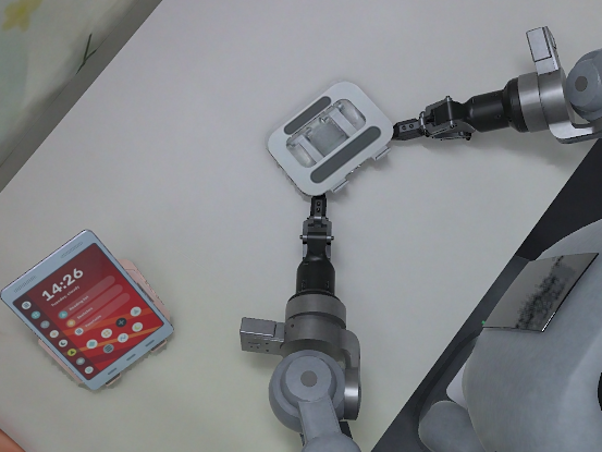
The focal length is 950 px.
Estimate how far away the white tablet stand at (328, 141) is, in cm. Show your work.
Actual span ~ 15.3 cm
Endpoints: (286, 174), (375, 105)
Apparent span = sqrt((375 - 286)**2 + (174 - 105)**2) = 113 px
Distance = focal length * actual span / apparent span = 950 * 15.3 / 113 = 128.6 cm
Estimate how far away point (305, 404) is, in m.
1.057
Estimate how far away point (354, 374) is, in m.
1.094
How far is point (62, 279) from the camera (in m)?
1.150
